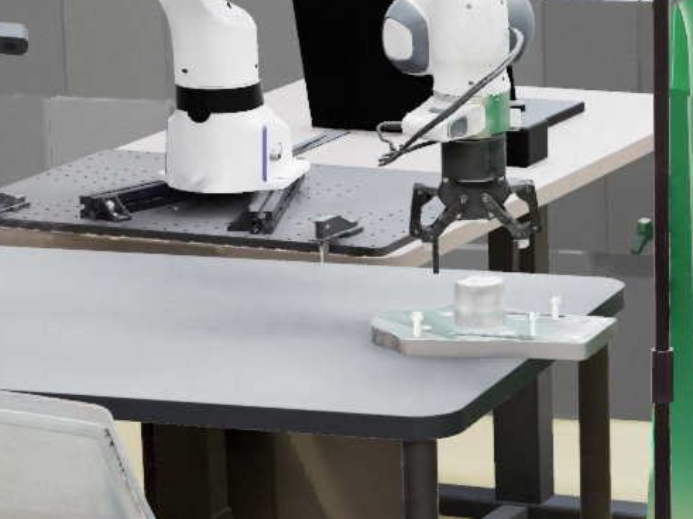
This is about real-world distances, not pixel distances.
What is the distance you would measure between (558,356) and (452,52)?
0.363 meters

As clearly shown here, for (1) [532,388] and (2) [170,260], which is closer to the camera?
(2) [170,260]

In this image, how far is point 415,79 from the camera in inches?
224.03

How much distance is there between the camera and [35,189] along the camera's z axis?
210.30 inches

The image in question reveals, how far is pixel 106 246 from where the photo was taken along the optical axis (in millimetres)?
5097

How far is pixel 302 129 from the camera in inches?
228.39

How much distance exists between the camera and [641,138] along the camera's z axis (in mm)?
5667

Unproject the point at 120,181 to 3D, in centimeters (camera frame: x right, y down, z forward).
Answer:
(-31.2, -10.8, 538.5)

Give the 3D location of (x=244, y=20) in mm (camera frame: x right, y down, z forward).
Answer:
(-133, -314, 5115)

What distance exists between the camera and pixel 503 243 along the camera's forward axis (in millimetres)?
6136

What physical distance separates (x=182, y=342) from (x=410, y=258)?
1.679 ft

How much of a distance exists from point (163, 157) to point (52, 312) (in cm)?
86.2

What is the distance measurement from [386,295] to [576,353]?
1.355ft

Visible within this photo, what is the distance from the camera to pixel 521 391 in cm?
617.6

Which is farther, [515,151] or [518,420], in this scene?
[518,420]

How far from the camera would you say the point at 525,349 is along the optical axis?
441.2cm

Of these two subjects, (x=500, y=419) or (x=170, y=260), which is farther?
(x=500, y=419)
